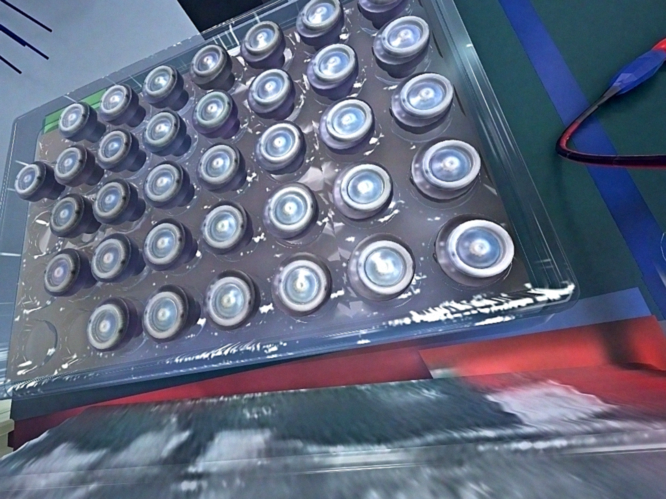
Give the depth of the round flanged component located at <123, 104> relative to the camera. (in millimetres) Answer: About 186 mm.
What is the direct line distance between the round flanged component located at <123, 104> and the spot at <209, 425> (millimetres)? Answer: About 264 mm.
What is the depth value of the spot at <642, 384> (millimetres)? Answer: About 96 mm.
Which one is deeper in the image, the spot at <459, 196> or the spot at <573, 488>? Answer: The spot at <459, 196>.
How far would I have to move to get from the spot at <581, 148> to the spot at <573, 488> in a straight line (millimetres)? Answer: About 176 mm.
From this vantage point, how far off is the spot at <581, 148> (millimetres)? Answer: About 135 mm.
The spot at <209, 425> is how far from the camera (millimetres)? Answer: About 125 mm.
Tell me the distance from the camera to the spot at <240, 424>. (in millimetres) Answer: About 121 mm.
